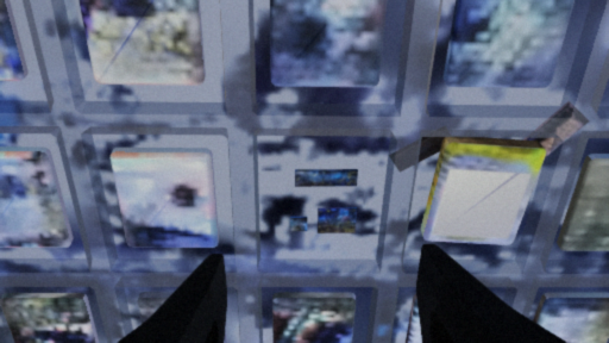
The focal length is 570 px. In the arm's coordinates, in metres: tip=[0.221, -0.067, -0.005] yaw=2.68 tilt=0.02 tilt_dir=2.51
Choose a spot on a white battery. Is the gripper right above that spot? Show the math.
White battery: at (479, 206)
Going straight down, the gripper lands at: (316, 187)
Error right in the picture ≈ 0.045 m
Error up in the picture ≈ -0.002 m
Picture right, in the arm's axes = (cos(yaw), sin(yaw)) = (cos(2.68), sin(2.68)) = (-0.895, 0.445)
Picture up, in the arm's axes = (-sin(yaw), cos(yaw)) = (-0.445, -0.895)
Move = error right × picture right + error up × picture up = 0.045 × (-0.895, 0.445) + (-0.002) × (-0.445, -0.895) = (-0.039, 0.022) m
New position = tip + move = (0.221, -0.067) + (-0.039, 0.022) = (0.182, -0.045) m
Distance to move = √((-0.039)² + 0.022²) = 0.045 m
Lined up (within 0.02 m)? 0.045 ≥ 0.02, so no
